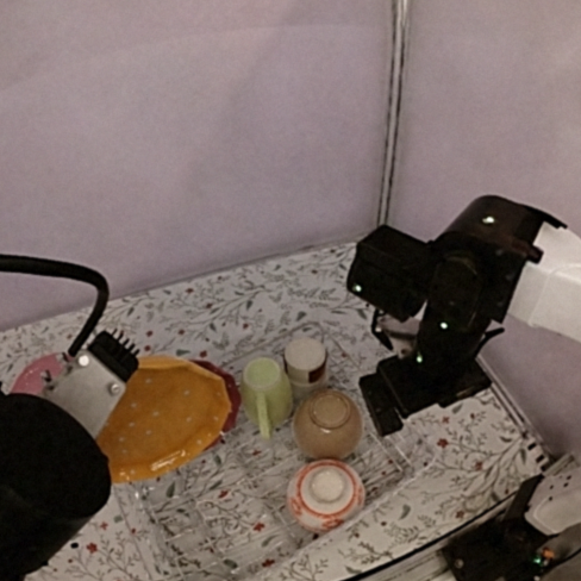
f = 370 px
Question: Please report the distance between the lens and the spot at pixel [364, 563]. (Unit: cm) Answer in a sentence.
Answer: The distance between the camera and the spot at pixel [364, 563] comes out to 42 centimetres.

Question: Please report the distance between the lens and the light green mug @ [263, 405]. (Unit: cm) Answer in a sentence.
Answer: The distance between the camera and the light green mug @ [263, 405] comes out to 50 centimetres.

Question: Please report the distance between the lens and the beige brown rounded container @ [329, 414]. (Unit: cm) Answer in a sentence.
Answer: The distance between the camera and the beige brown rounded container @ [329, 414] comes out to 51 centimetres.

